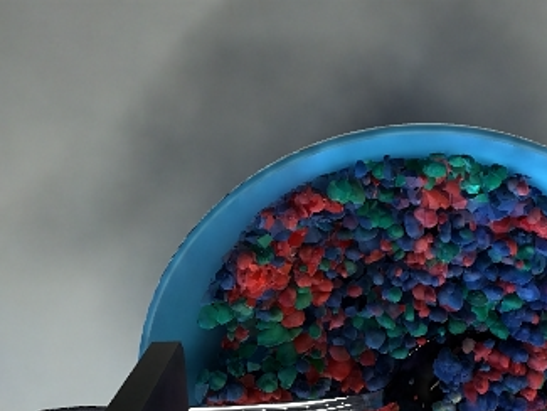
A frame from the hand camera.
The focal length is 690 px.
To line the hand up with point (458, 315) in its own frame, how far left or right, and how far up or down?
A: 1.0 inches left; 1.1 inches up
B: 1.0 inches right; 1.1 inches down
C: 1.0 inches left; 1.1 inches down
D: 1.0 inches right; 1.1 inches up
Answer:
B: 1.0 inches right; 1.1 inches down
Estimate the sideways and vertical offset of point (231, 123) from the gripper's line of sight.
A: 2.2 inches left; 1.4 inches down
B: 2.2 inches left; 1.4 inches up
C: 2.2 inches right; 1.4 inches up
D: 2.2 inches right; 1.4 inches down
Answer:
B: 2.2 inches left; 1.4 inches up
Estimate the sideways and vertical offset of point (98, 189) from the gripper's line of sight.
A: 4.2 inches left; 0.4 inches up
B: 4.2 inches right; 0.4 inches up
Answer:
A: 4.2 inches left; 0.4 inches up
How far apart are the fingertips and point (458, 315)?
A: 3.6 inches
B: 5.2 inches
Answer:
A: 3.6 inches
